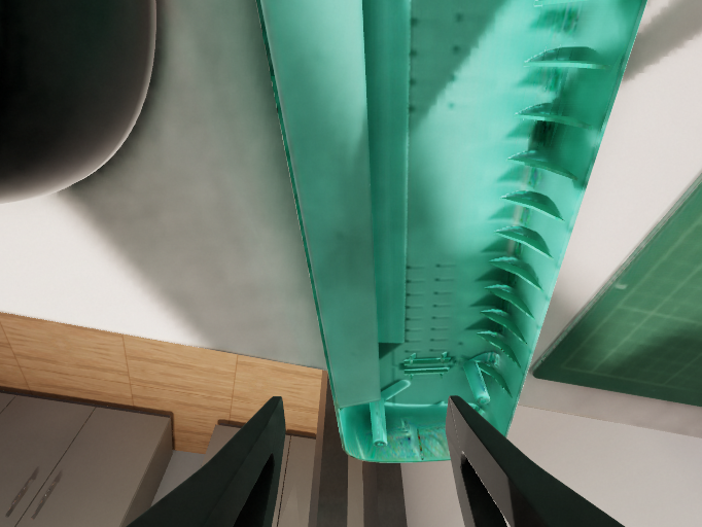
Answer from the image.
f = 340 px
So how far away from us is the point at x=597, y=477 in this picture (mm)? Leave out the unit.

969

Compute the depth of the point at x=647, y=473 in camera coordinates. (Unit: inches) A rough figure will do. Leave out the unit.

33

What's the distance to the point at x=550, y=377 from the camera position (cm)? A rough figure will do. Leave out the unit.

21

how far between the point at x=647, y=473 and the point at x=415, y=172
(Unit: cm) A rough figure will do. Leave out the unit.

115

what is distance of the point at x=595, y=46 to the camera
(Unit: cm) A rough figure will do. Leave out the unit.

10

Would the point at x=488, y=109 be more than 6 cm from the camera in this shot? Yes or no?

yes

